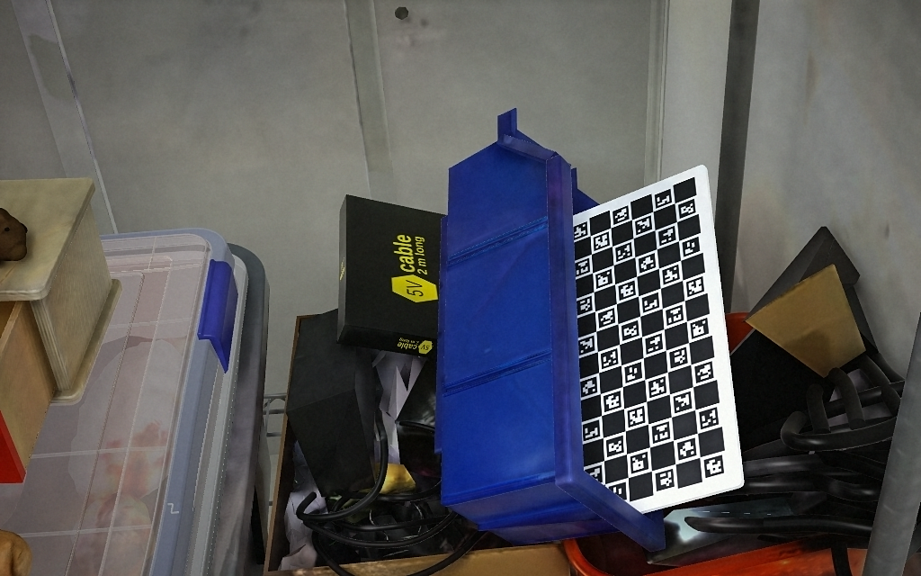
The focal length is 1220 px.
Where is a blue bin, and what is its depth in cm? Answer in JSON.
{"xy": [531, 421], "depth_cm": 87.9}
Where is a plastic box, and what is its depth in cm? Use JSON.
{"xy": [199, 503], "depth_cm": 86.8}
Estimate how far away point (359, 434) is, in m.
0.97
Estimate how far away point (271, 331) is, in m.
2.10
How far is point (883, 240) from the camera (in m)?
0.97
